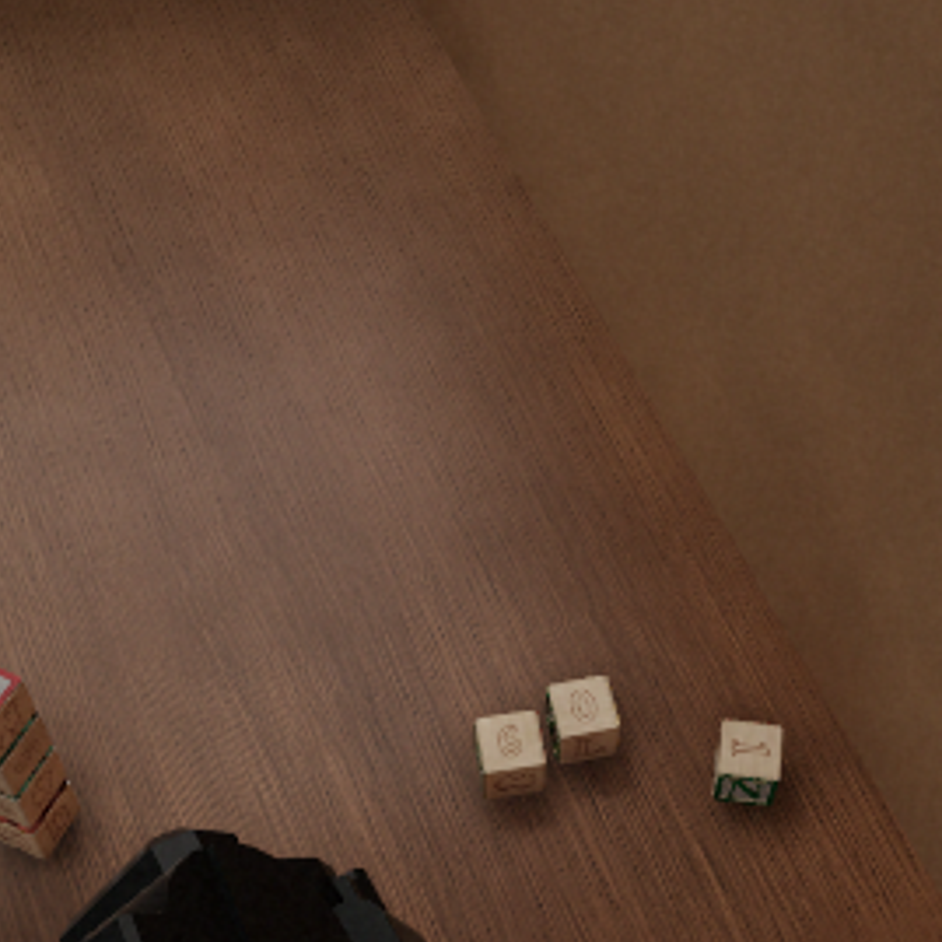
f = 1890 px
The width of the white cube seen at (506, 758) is 3cm.
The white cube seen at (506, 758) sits 89cm from the camera.
